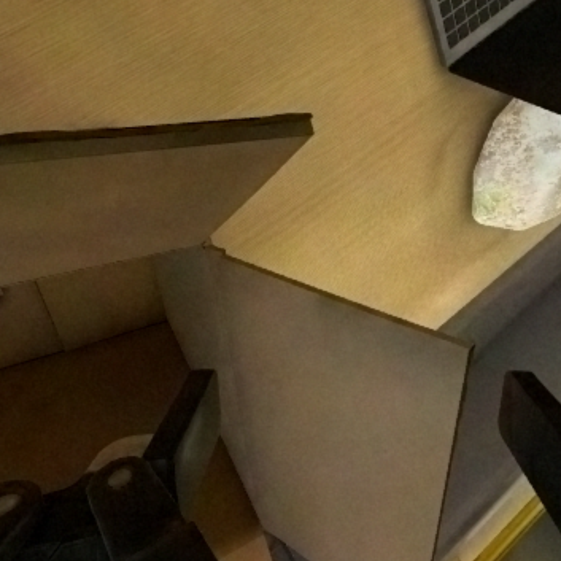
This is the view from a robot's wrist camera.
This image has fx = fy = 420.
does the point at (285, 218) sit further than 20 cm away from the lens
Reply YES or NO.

YES

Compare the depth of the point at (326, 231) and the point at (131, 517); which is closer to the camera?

Weighing the point at (326, 231) against the point at (131, 517) for camera distance, the nearer is the point at (131, 517).

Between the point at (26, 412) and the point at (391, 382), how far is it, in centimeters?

The 3D distance between the point at (391, 382) and the point at (26, 412) comes to 34.9 cm.

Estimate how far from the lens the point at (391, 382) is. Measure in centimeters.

The camera sees the point at (391, 382) at a depth of 13.4 cm.

